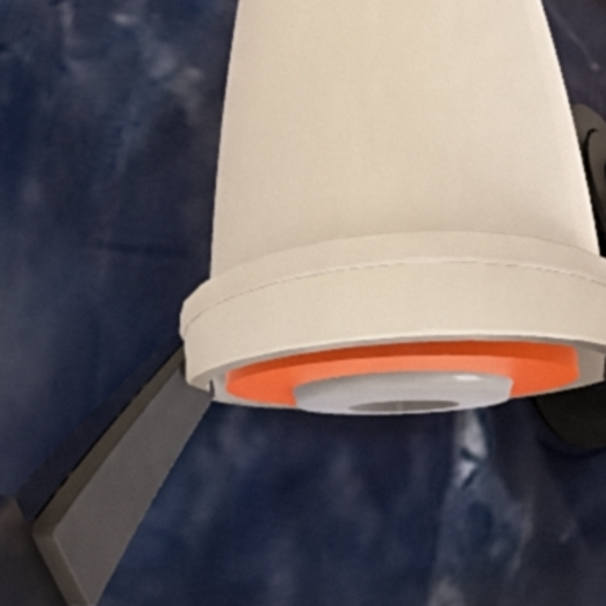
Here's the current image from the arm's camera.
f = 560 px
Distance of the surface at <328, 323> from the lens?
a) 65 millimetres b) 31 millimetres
a)
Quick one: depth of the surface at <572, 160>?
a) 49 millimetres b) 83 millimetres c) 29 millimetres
b)
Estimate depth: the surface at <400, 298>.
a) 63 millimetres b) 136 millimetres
a)
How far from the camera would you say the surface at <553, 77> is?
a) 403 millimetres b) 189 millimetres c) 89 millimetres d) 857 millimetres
c)
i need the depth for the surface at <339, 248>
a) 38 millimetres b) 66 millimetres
b)
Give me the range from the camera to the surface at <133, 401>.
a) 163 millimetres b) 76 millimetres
b)
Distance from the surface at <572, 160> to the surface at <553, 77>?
18 millimetres.
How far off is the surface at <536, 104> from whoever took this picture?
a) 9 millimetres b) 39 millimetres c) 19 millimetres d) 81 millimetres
d)
